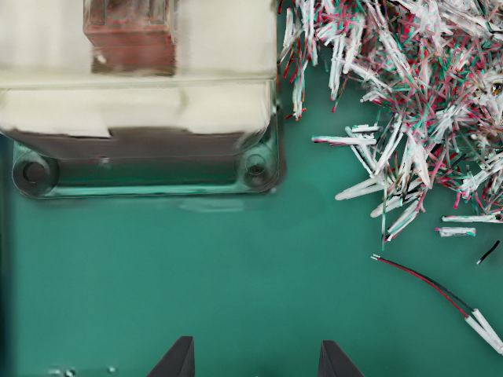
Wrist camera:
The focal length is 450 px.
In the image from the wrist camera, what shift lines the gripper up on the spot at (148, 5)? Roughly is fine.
Left 1 inch, up 3 inches
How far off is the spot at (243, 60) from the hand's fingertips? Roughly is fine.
Around 4 inches
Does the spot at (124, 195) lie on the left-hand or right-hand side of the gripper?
Left
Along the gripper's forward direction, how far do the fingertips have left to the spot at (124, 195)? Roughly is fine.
Around 4 inches
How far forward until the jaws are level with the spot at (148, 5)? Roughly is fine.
Around 3 inches
